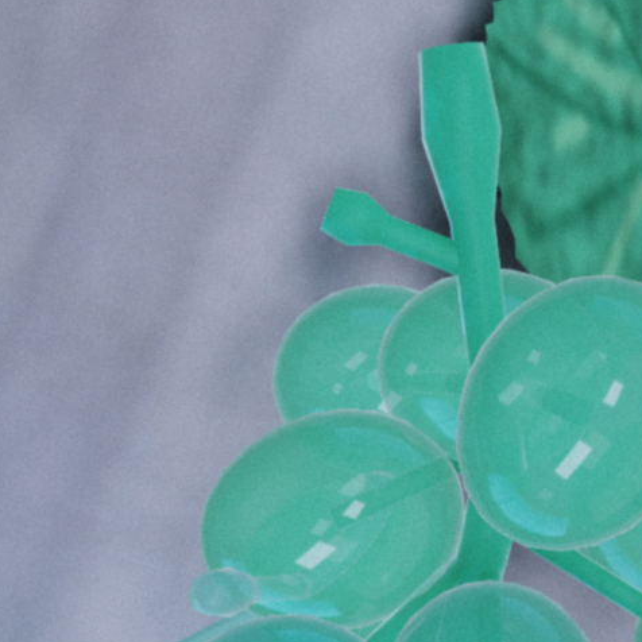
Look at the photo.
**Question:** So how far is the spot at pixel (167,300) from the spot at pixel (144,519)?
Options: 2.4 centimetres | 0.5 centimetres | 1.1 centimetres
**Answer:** 2.4 centimetres

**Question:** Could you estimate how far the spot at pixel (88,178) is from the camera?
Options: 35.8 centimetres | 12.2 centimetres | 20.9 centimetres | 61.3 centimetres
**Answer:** 12.2 centimetres

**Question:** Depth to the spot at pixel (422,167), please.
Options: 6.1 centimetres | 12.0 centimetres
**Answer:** 12.0 centimetres

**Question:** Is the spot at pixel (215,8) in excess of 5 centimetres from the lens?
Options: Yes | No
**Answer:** Yes

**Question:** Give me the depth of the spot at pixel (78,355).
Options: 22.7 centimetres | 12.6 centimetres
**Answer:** 12.6 centimetres

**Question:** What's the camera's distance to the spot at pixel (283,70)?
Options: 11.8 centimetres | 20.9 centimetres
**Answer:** 11.8 centimetres

